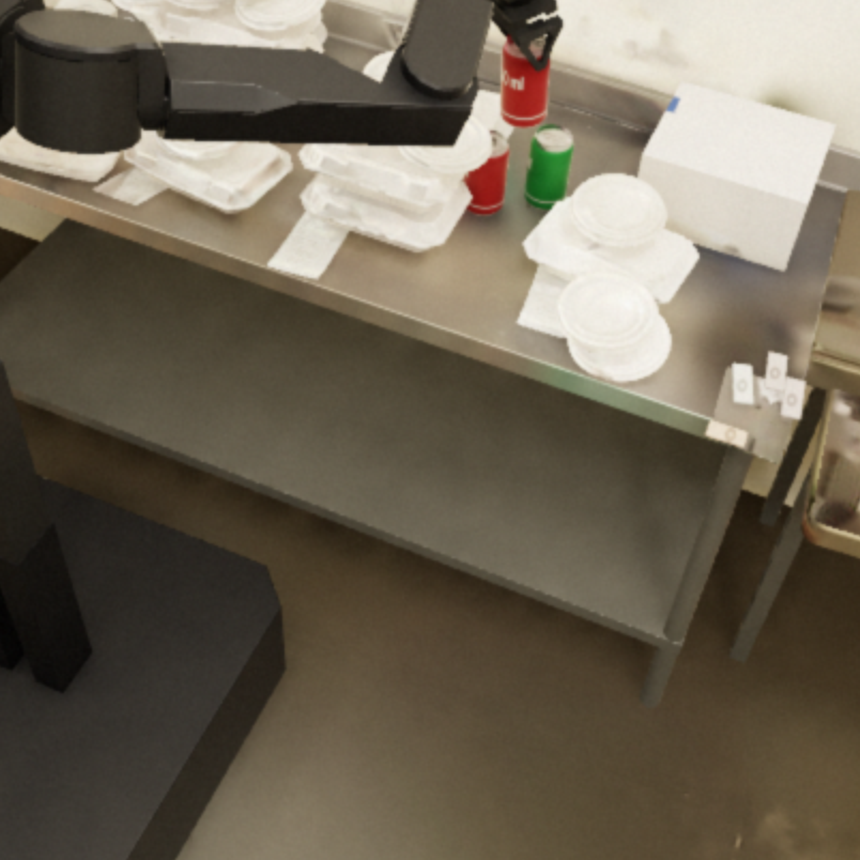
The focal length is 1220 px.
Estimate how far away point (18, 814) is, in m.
1.765
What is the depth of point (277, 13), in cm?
178.8
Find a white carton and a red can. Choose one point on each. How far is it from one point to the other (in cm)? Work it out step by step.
White carton: at (711, 137), depth ≈ 183.4 cm
Red can: at (523, 108), depth ≈ 166.0 cm
Offset in the image plane ≈ 29.1 cm
Depth offset = 183.4 - 166.0 = 17.4 cm
Total distance = √(offset in the image plane² + depth offset²) = √(29.1² + 17.4²) = 33.9 cm
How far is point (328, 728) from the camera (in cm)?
216.1
